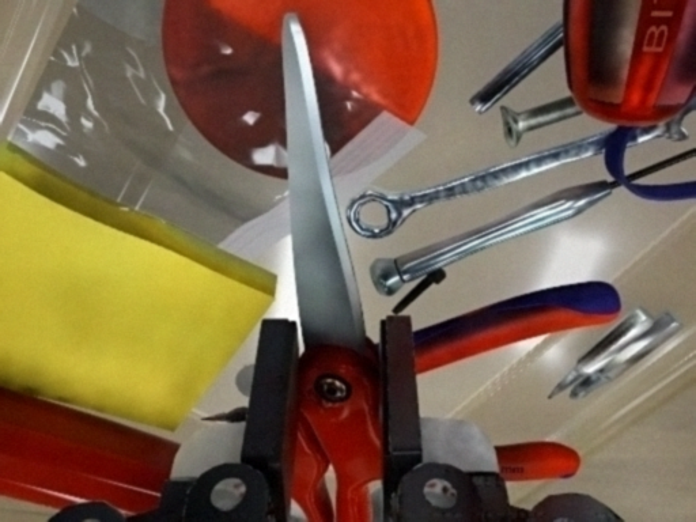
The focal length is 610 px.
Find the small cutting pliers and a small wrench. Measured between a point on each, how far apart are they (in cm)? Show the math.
Small cutting pliers: at (551, 302), depth ~ 16.7 cm
Small wrench: at (396, 215), depth ~ 15.8 cm
Offset in the image plane ~ 4.9 cm
Depth offset = 16.7 - 15.8 = 0.9 cm
Distance = sqrt(offset in the image plane**2 + depth offset**2) = sqrt(4.9**2 + 0.9**2) = 5.0 cm
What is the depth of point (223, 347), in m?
0.17
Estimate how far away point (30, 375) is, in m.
0.18
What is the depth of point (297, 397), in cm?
12.6
